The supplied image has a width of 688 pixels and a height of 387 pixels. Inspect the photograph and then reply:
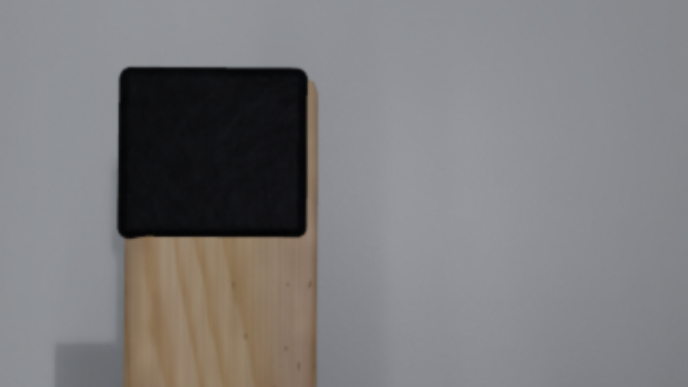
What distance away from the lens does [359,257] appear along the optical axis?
239 mm

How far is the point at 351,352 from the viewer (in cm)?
23.8

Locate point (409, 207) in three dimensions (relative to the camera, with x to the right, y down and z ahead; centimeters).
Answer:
(1.7, 0.4, 24.1)

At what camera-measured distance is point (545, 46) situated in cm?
24.7

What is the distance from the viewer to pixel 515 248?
0.24m

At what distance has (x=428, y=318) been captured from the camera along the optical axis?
24.0cm

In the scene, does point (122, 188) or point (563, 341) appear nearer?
point (122, 188)

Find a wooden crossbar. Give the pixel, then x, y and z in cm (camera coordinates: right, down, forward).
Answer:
(218,248), at (-1.8, 0.8, 12.8)

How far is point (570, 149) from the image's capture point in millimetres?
246

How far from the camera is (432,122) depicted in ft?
0.80

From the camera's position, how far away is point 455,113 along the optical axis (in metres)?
0.24

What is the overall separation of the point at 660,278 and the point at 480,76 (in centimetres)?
7.1

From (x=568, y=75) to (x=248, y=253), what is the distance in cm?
14.5

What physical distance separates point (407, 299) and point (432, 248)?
0.049 feet

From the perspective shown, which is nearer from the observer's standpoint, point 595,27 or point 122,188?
point 122,188

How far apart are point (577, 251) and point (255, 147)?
0.455 feet

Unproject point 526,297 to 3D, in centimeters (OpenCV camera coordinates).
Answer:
(4.7, 2.8, 24.3)
